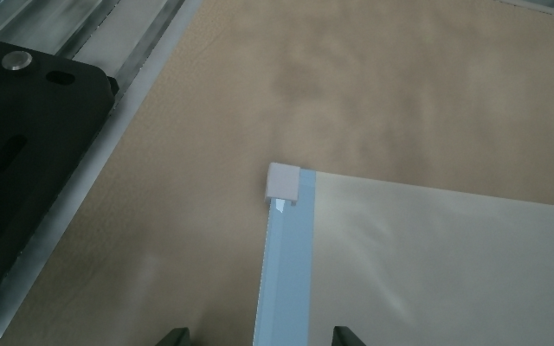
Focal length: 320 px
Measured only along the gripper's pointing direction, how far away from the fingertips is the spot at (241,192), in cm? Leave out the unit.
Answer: 4.2
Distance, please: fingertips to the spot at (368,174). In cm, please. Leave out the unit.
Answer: 7.5
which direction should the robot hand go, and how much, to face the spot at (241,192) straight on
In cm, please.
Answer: left: 0.8 and up: 2.9
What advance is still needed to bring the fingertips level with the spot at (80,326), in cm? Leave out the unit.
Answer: 0.7
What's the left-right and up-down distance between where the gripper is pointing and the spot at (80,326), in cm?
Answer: left: 5.2 and up: 0.1
